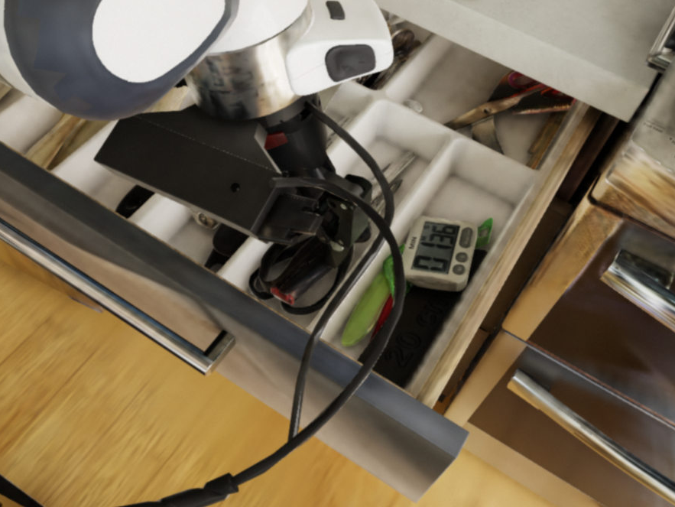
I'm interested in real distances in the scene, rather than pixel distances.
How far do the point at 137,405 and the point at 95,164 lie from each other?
78.5cm

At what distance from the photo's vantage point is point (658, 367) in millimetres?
687

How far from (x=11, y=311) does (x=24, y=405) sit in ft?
0.73

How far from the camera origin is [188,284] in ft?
1.43

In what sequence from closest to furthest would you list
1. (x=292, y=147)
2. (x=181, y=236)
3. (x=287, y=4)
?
(x=287, y=4), (x=292, y=147), (x=181, y=236)

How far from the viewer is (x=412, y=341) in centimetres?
51.6

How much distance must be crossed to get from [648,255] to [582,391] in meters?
0.30

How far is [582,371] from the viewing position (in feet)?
2.54

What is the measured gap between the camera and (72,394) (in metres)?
1.26

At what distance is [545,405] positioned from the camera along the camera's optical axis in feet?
2.66

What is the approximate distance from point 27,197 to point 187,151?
8.06 inches

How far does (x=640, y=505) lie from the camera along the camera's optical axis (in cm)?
94.9

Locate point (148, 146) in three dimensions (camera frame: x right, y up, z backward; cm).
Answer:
(-11.4, 6.5, -37.5)

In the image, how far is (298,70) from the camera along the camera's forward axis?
1.179ft

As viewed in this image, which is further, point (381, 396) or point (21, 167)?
point (21, 167)

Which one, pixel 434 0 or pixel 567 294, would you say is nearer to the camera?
pixel 434 0

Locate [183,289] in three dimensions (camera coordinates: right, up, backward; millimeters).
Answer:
(-110, -26, -439)

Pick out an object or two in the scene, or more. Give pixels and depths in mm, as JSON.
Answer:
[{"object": "drawer", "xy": [153, 268], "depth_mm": 442}, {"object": "black kitchen scissors", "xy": [302, 264], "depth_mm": 538}]
